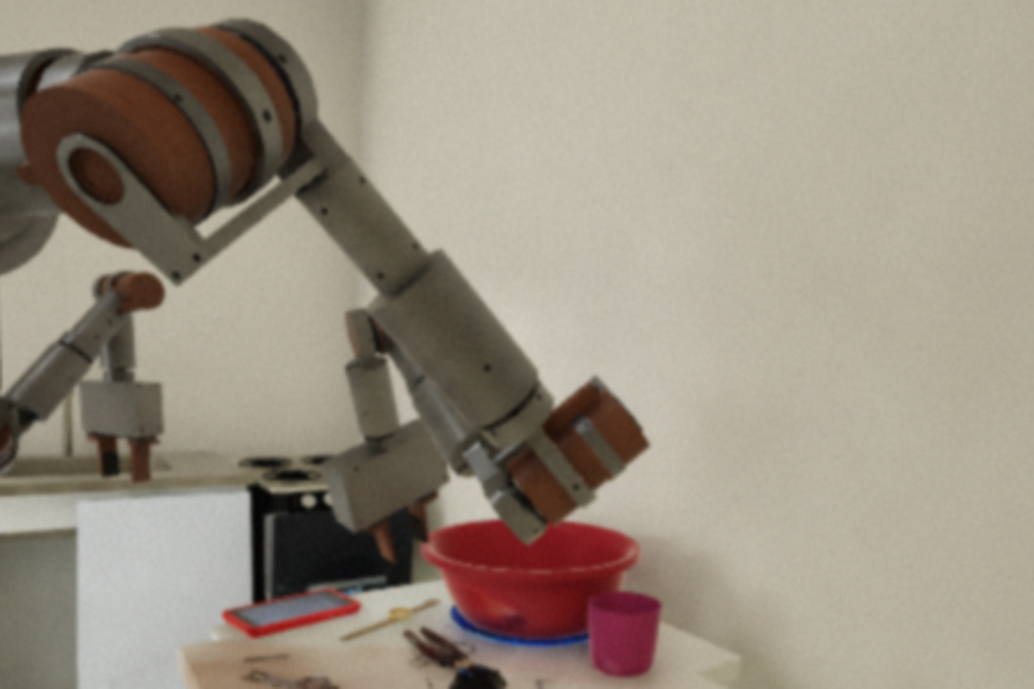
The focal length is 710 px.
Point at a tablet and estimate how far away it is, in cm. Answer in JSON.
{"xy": [239, 618], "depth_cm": 108.5}
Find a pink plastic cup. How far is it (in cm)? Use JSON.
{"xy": [627, 636], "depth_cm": 94.6}
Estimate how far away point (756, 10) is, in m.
1.050
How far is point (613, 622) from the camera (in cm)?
94.7
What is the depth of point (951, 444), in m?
0.839
